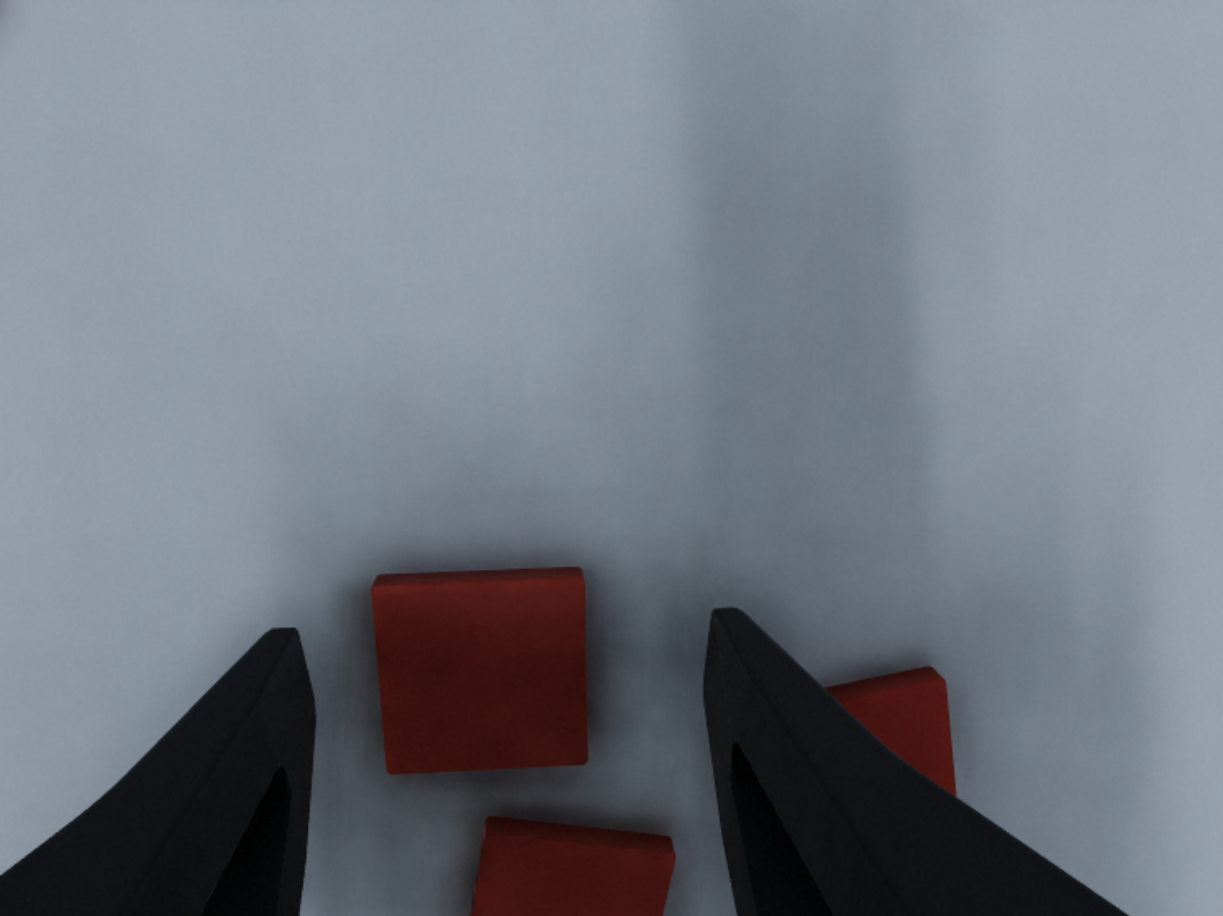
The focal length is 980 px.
### I'd like to know the width of the red square tile near column 459, row 644.
About 1.0 inches.

### Give the depth of the red square tile near column 459, row 644 relative to the camera.
About 4.7 inches.

